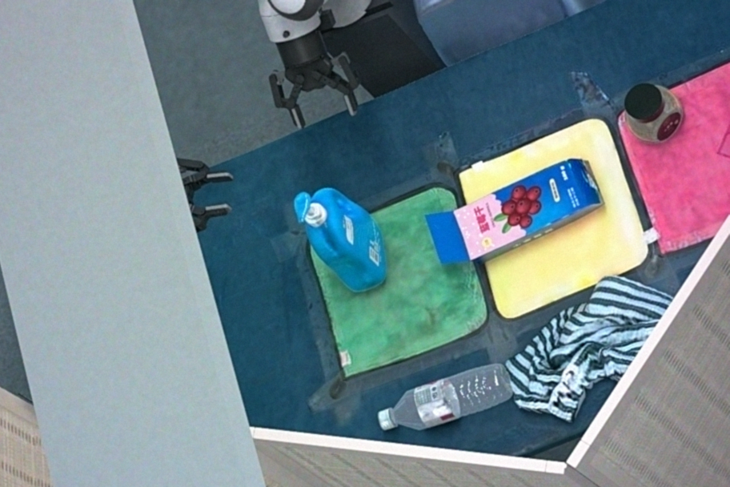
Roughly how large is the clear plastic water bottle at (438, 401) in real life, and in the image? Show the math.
Real span ≈ 21.3 cm
Edge pixels: (389, 418), (510, 378)
Apparent span = √((510 - 389)² + (418 - 378)²) = 127 px
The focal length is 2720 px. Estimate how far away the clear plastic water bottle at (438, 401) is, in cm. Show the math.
Depth = focal length × real span / apparent span = 2720 × 21.3 / 127 = 456.2 cm
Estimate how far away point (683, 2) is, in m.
4.614
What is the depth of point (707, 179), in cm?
448.8
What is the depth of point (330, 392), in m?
4.636
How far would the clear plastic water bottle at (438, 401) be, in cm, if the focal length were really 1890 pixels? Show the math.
Depth = focal length × real span / apparent span = 1890 × 21.3 / 127 = 317.0 cm
